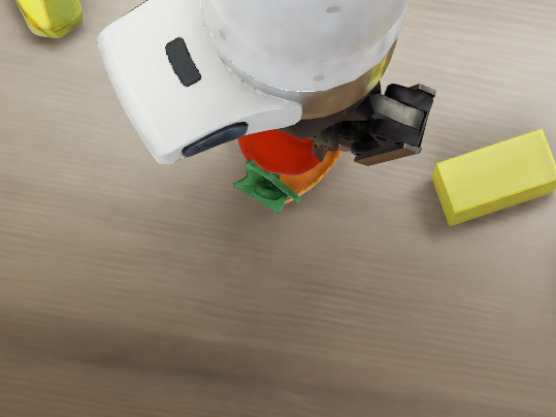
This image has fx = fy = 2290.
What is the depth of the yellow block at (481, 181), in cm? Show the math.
Real size ≈ 6.4 cm
Endpoints: (438, 196), (553, 158)
Size in pixels = √((553 − 438)² + (196 − 158)²) = 121 px
Depth = focal length × real size ÷ size in pixels = 2290 × 6.4 ÷ 121 = 121.1 cm
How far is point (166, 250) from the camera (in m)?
1.23
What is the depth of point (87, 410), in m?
1.21
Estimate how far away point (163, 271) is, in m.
1.22
